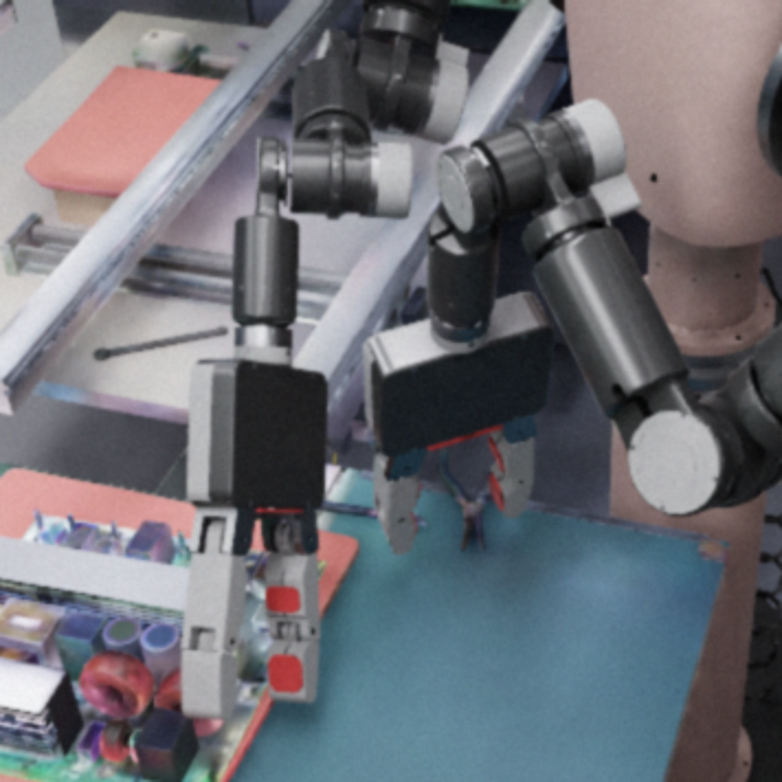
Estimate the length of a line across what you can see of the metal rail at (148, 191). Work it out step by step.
Actual span ≈ 6.5 cm
Endpoints: (134, 180), (175, 214)
Span in the image = √((175 - 134)² + (214 - 180)²) = 53 px
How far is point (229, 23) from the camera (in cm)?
256.4
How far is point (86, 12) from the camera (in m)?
2.634
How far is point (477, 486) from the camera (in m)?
2.639
